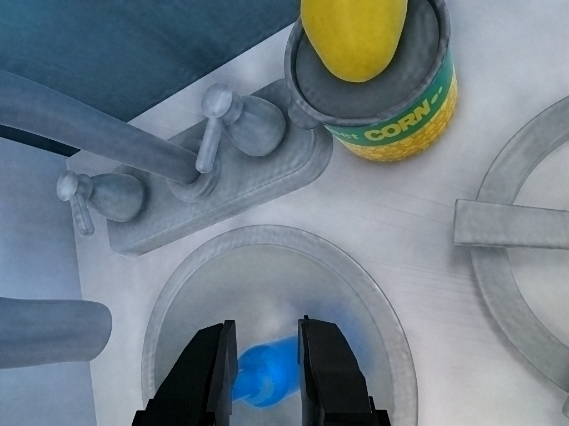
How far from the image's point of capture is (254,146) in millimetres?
205

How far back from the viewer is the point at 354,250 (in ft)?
0.68

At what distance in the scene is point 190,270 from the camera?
0.812 ft

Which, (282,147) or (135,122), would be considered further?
(135,122)

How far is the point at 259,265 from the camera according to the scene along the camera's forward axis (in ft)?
0.85

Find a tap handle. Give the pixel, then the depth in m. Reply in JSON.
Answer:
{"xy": [261, 118], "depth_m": 0.197}

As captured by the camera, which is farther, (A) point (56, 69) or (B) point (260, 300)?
(B) point (260, 300)

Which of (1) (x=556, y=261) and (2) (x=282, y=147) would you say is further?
(2) (x=282, y=147)

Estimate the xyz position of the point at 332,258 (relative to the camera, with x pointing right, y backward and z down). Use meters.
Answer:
(0.024, -0.209, 0.023)

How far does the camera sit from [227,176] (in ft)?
0.76

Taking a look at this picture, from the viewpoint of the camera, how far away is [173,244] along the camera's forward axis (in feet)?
0.85

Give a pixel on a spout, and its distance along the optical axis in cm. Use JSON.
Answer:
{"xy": [144, 148], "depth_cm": 19.2}

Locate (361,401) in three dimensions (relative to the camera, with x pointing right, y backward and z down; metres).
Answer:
(0.019, -0.102, 0.046)

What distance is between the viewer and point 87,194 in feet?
0.73

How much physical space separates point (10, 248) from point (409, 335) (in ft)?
0.78

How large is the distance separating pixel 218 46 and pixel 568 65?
7.11 inches

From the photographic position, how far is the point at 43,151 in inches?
11.91

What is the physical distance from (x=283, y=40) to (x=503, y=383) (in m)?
0.21

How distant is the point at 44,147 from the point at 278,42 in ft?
0.62
